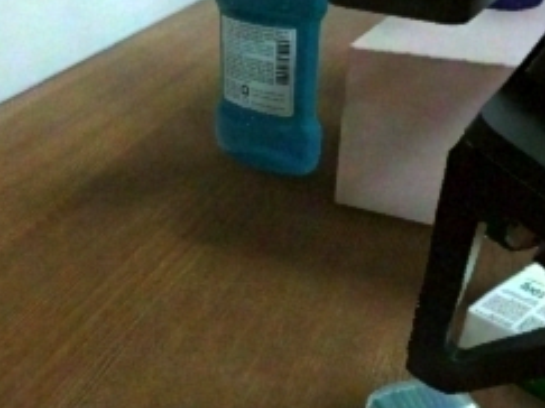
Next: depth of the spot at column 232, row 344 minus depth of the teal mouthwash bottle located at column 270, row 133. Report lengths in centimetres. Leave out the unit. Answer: -13.4
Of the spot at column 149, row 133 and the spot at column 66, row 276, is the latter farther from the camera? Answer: no
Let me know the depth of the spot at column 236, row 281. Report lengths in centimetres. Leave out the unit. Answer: 34.3
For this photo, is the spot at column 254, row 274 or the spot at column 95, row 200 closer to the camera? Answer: spot at column 254, row 274
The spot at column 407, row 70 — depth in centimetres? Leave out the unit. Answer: 36.6
